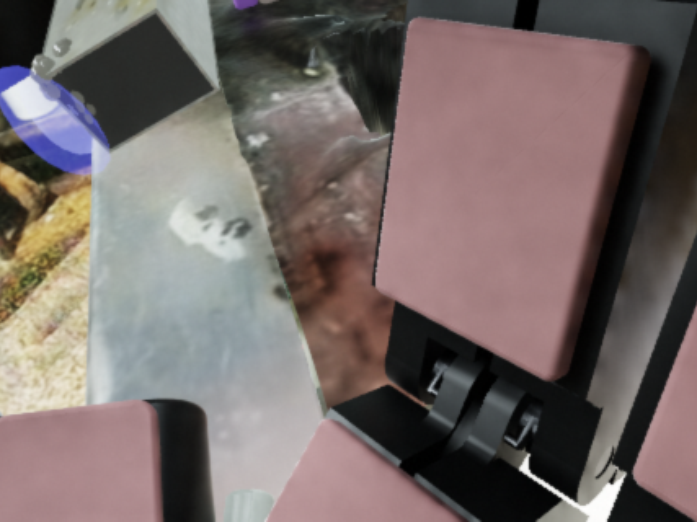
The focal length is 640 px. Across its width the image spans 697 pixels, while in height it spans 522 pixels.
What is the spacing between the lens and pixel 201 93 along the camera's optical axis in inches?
3.80

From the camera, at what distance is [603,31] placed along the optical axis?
50 millimetres

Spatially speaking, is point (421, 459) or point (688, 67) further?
point (421, 459)

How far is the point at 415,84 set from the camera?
0.062 m

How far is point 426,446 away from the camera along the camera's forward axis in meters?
0.072

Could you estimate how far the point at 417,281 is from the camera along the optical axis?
0.220 feet

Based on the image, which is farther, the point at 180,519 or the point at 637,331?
the point at 180,519

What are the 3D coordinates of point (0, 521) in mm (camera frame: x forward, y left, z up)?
(74, 40, -30)

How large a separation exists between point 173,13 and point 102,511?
6.7 centimetres

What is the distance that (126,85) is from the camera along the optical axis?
4.33 inches

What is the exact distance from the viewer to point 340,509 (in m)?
0.068

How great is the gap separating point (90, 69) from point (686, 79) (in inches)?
3.57

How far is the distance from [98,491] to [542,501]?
51mm

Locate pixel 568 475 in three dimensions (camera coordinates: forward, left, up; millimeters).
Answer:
(65, -23, -22)

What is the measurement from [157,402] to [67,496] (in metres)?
0.016

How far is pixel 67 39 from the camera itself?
0.300ft

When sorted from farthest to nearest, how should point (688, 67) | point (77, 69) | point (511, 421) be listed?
point (77, 69)
point (511, 421)
point (688, 67)
